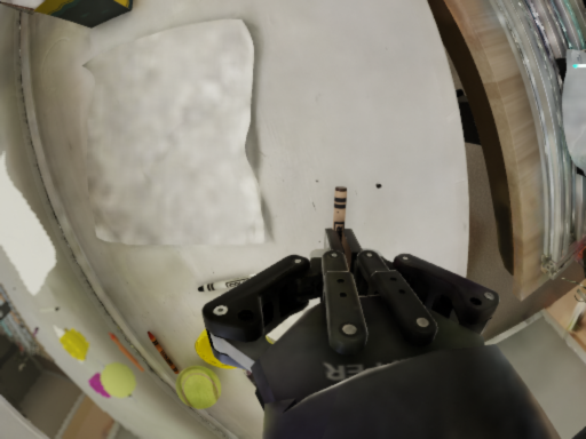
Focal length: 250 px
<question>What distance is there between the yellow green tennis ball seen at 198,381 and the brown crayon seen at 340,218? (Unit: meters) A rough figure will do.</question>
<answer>0.27 meters</answer>
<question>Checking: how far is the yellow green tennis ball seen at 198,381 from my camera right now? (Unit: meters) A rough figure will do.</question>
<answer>0.26 meters</answer>
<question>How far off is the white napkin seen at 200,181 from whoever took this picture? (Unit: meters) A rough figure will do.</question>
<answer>0.21 meters</answer>
